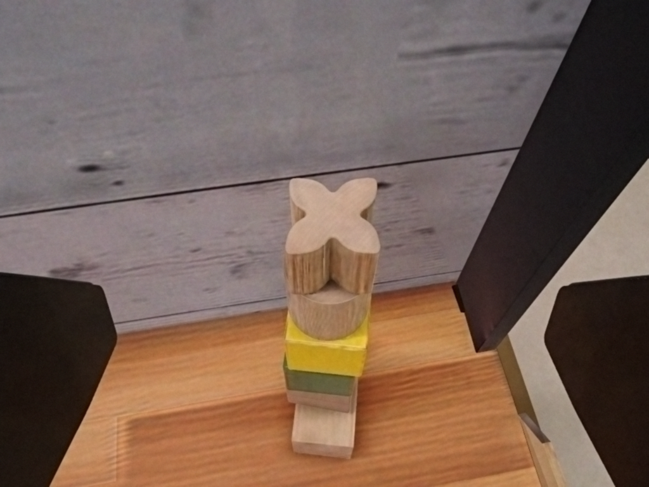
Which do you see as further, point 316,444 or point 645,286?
point 316,444

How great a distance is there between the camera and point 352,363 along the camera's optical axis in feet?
0.636

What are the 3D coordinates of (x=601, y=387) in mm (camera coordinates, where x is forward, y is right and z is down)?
(71, 36, 19)

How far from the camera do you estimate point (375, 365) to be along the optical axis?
0.300 metres

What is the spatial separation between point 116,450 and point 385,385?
14.2 centimetres

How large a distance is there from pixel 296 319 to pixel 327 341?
1.4 cm

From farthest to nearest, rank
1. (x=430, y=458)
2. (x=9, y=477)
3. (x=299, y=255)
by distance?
(x=430, y=458) > (x=299, y=255) > (x=9, y=477)

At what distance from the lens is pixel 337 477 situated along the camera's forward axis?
0.888 ft

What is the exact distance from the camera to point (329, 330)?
17.4 centimetres

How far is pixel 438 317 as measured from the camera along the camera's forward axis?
0.315 meters

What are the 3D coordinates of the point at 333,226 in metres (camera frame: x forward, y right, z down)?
(0.141, 0.002, -0.005)

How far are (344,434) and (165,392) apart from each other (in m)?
0.103

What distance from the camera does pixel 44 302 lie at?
66 millimetres

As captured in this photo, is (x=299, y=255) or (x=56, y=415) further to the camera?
(x=299, y=255)

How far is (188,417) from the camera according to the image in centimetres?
28.5

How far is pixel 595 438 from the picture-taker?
0.072m
